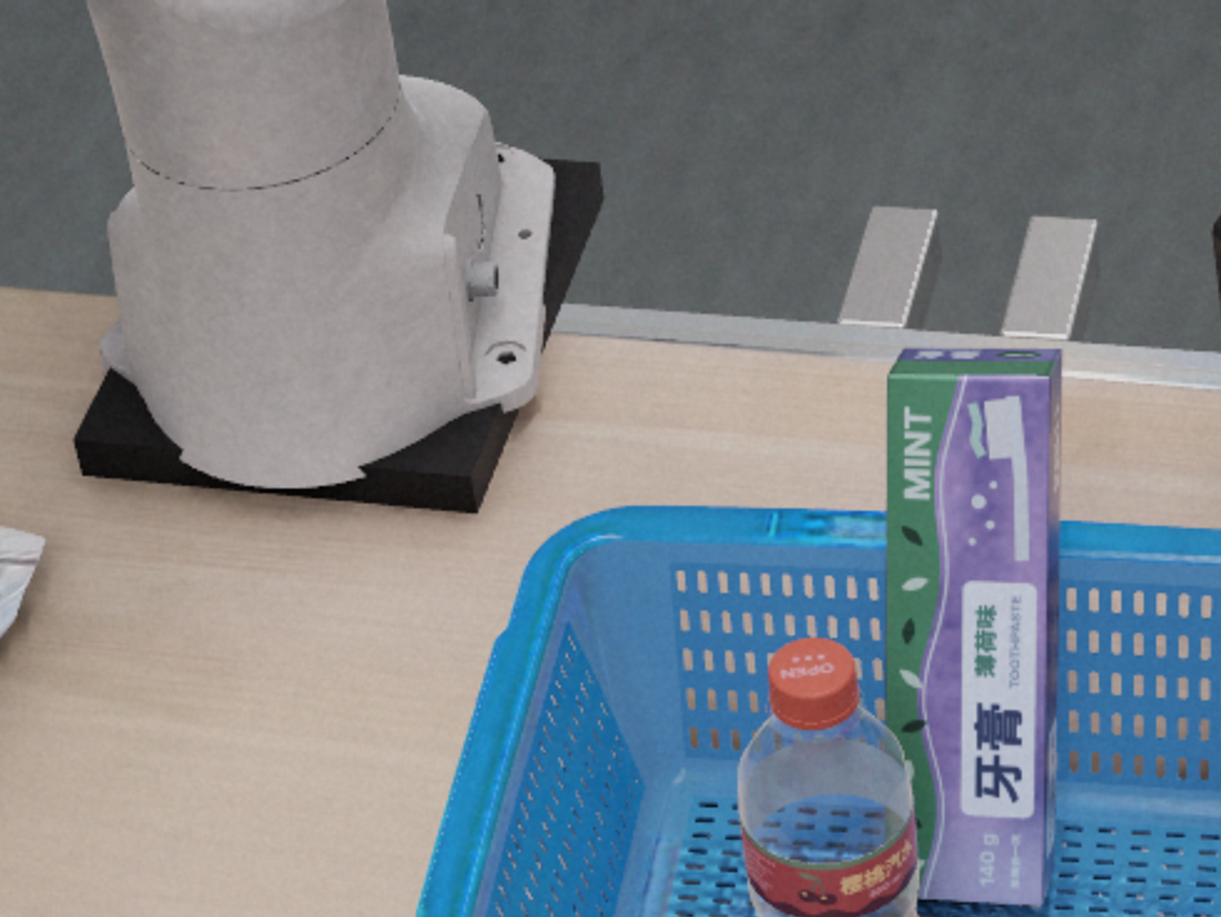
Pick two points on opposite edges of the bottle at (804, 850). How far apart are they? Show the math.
True size ≈ 5.7 cm
Edges: (745, 856), (916, 839)
Size in pixels = √((916 − 745)² + (856 − 839)²) = 172 px
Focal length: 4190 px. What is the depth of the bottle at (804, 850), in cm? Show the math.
Depth = focal length × true size ÷ size in pixels = 4190 × 5.7 ÷ 172 = 138.9 cm
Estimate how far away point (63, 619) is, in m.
1.664
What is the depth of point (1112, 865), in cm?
148.6
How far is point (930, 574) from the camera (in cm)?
143.1
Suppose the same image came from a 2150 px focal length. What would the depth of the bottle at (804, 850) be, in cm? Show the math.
Depth = focal length × true size ÷ size in pixels = 2150 × 5.7 ÷ 172 = 71.2 cm
